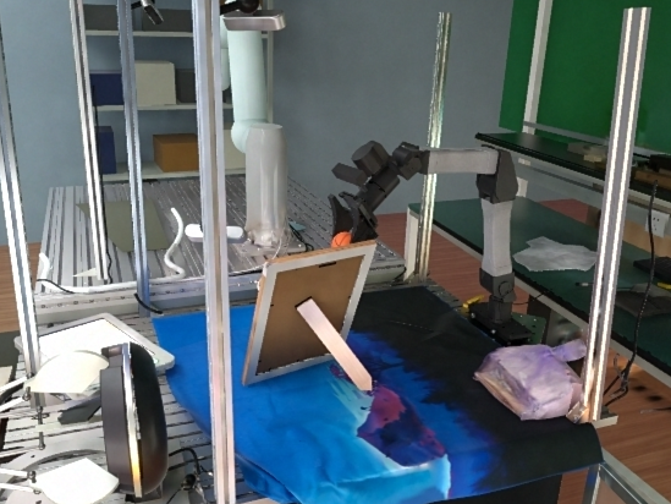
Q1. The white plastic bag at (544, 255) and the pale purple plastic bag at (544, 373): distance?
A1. about 1.00 m

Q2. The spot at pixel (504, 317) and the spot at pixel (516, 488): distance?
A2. about 0.43 m

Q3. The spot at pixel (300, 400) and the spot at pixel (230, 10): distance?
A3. about 0.83 m

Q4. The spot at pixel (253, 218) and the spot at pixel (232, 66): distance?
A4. about 0.49 m

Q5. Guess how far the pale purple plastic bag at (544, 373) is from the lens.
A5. about 1.38 m

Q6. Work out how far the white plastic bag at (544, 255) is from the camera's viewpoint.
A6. about 2.30 m

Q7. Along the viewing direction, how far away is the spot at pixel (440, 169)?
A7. about 1.45 m

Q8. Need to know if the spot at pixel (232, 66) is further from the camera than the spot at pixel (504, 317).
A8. yes

